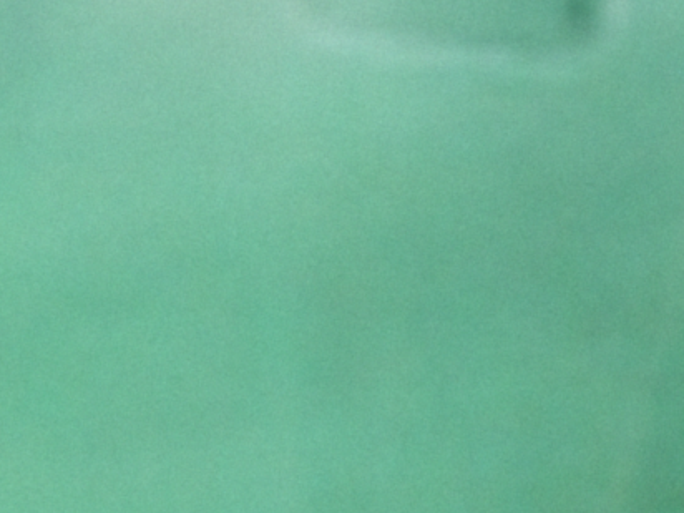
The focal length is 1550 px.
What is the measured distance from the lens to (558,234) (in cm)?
15.6

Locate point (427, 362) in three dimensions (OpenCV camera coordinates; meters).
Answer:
(0.009, 0.011, 0.158)

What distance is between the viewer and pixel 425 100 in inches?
6.01

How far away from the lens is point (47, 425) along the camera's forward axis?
15.7 cm

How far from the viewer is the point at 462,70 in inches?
6.00

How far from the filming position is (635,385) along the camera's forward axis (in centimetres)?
16.0

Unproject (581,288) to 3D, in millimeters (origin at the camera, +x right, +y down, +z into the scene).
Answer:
(24, 3, 158)

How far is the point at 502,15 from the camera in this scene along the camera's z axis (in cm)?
15.1

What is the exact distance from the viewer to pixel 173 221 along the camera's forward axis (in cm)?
15.4

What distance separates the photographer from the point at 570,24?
15.2 cm

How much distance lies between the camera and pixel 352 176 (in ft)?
0.51

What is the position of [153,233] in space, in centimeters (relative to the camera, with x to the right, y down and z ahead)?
(-1.9, -0.2, 15.4)
